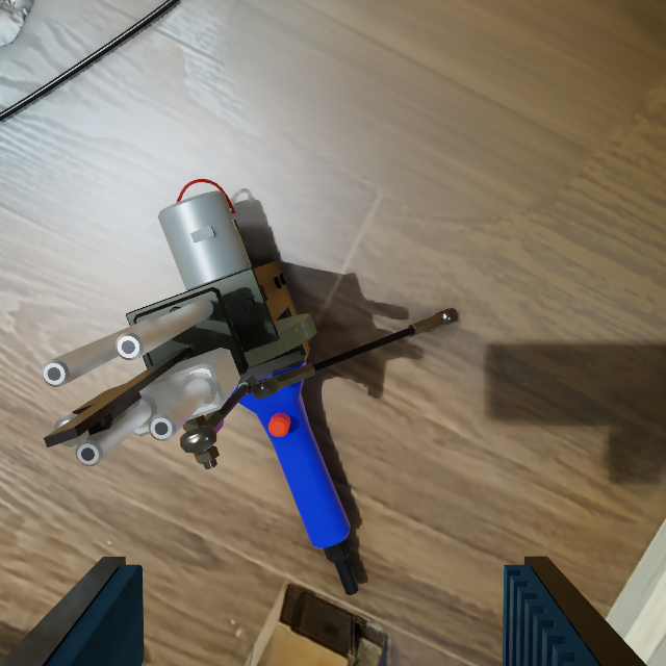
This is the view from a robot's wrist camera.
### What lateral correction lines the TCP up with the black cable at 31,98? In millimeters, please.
184 mm to the left

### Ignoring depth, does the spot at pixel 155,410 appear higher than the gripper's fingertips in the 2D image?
yes

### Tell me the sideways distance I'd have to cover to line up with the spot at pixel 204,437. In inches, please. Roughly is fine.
2 in to the left

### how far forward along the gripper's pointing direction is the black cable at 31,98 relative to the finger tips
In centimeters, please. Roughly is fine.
33 cm

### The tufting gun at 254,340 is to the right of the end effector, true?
no

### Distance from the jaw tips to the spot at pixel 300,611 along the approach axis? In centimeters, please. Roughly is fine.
33 cm

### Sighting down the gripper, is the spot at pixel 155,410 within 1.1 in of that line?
no

